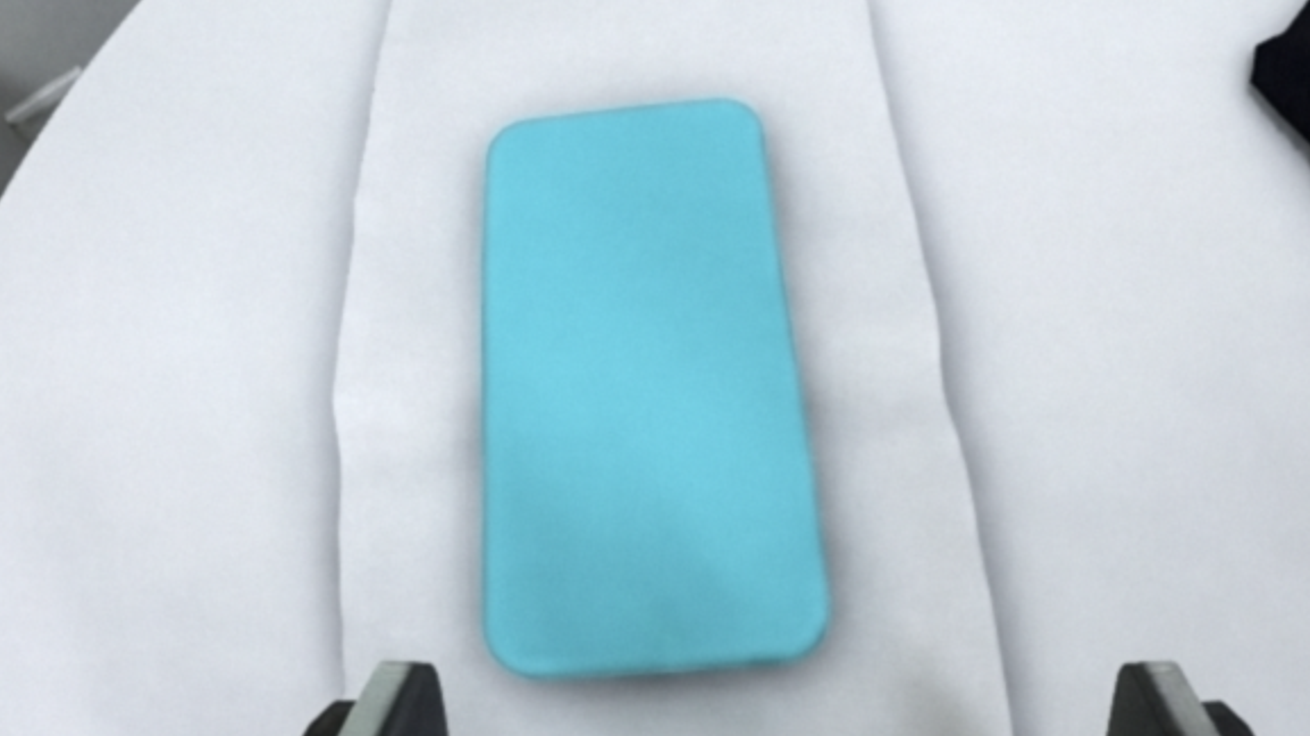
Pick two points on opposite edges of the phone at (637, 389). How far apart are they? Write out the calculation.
True span ≈ 6.9 cm
Endpoints: (481, 401), (799, 377)
Span in pixels = sqrt((799 - 481)^2 + (401 - 377)^2) = 319 px
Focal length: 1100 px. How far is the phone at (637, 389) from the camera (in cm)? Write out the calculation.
Distance from the camera = focal length * true span / span in pixels = 1100 * 6.9 / 319 = 23.8 cm
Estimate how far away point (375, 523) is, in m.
0.232
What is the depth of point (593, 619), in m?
0.212
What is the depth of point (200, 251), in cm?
27.8
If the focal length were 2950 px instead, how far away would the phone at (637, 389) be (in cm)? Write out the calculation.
Distance from the camera = focal length * true span / span in pixels = 2950 * 6.9 / 319 = 63.8 cm
